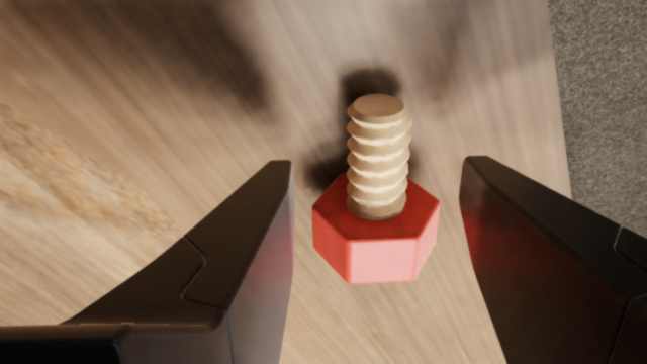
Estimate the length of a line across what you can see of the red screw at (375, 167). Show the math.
Actual span ≈ 3.8 cm
Edge pixels: (375, 94), (375, 282)
Apparent span = 282 - 94 = 188 px
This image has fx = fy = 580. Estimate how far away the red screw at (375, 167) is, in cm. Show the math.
Distance from the camera = focal length × actual span / apparent span = 580 × 3.8 / 188 = 11.7 cm
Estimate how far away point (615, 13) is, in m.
0.985
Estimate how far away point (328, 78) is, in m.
0.113
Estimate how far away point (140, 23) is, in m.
0.102
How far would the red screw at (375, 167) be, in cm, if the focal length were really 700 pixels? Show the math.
Distance from the camera = focal length × actual span / apparent span = 700 × 3.8 / 188 = 14.1 cm
